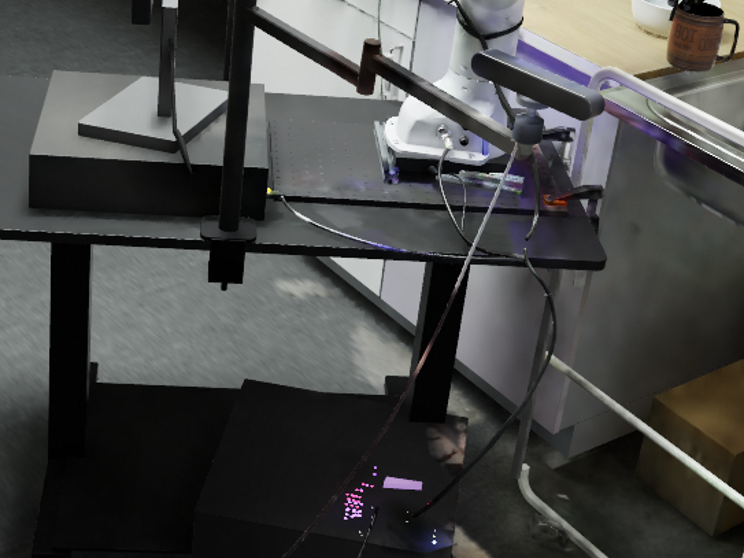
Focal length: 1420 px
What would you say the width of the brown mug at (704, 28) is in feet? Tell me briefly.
Roughly 0.4 ft.
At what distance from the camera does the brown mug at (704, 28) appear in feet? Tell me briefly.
Maybe 8.4 ft.
